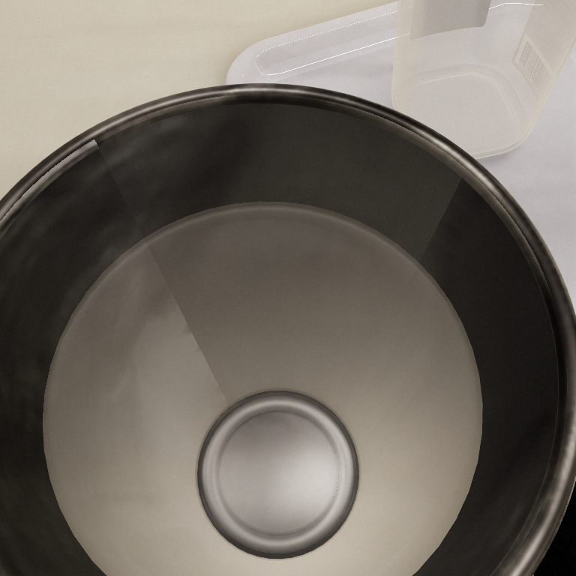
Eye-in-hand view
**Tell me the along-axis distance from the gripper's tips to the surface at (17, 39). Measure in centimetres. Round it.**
25 cm

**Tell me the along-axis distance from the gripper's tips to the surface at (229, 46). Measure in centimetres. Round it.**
24 cm

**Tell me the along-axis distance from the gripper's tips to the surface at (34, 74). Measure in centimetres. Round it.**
23 cm

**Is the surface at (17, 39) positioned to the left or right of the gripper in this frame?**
left

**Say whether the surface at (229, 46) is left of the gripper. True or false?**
true

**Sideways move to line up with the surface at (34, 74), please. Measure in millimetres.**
126 mm left

